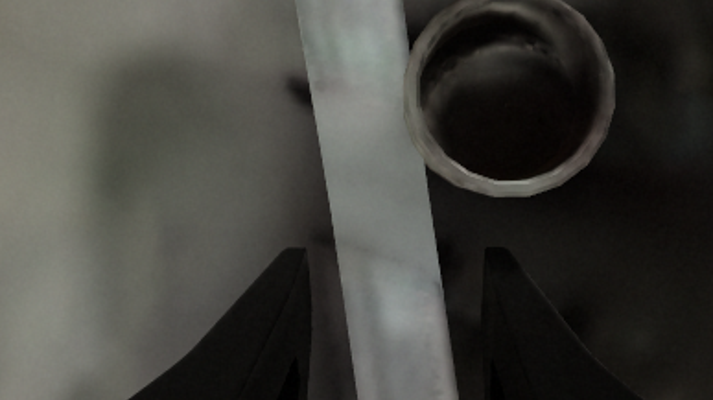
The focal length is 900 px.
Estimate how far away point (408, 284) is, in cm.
12.5
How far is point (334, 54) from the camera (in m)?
0.128
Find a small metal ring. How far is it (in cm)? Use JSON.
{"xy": [518, 105], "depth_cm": 12.9}
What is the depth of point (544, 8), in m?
0.114
